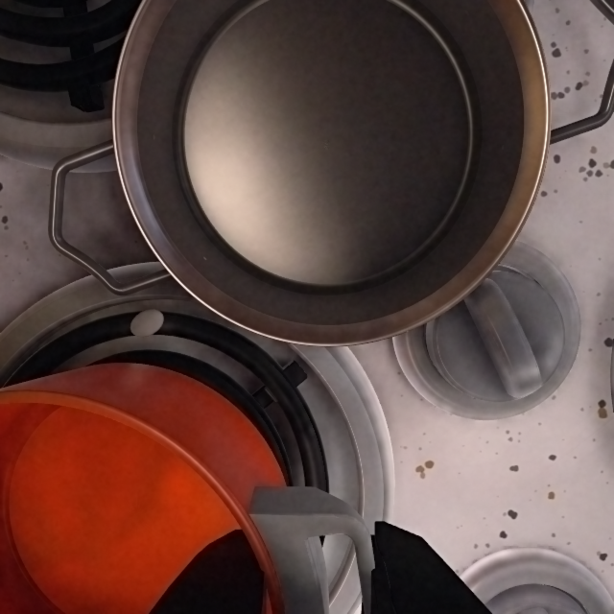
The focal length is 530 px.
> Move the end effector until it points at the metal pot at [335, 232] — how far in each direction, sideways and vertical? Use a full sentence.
You point straight at the metal pot at [335, 232] after moving 0.006 meters to the right and 0.075 meters up.
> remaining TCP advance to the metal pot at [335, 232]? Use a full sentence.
The forward distance from the fingertips along the gripper's axis to the metal pot at [335, 232] is 0.050 meters.
